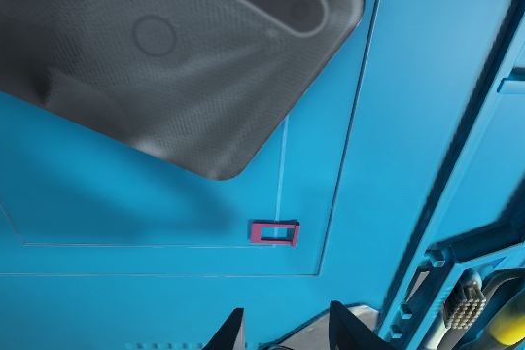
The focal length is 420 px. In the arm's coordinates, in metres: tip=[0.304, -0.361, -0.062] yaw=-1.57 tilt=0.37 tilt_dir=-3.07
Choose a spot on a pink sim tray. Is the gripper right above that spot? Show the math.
Pink sim tray: at (256, 233)
Where the gripper would land: (281, 234)
Gap right in the picture ~ -0.010 m
Gap up in the picture ~ 0.003 m
Picture right, in the arm's axes = (cos(yaw), sin(yaw)) = (cos(-1.57), sin(-1.57)) = (0.001, -1.000)
Picture up, in the arm's axes = (-sin(yaw), cos(yaw)) = (1.000, 0.001)
Move = gap right * picture right + gap up * picture up = -0.010 * (0.001, -1.000) + 0.003 * (1.000, 0.001) = (0.003, 0.010) m
Goal = tip + move = (0.304, -0.361) + (0.003, 0.010) = (0.307, -0.351) m
Distance to move = sqrt(0.003**2 + 0.010**2) = 0.010 m
Lined up (within 0.02 m)? 0.010 < 0.02, so yes
